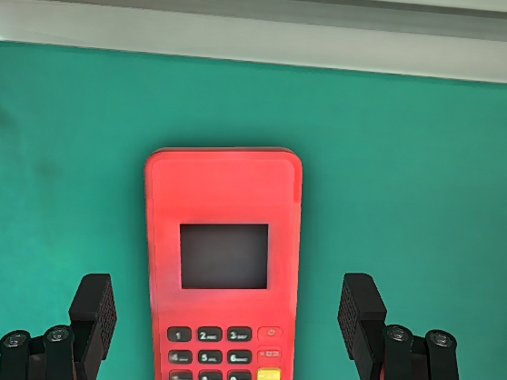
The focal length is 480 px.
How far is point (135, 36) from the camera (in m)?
0.180
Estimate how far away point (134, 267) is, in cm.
21.0
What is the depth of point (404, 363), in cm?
11.1
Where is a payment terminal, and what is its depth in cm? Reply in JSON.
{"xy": [226, 237], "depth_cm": 19.6}
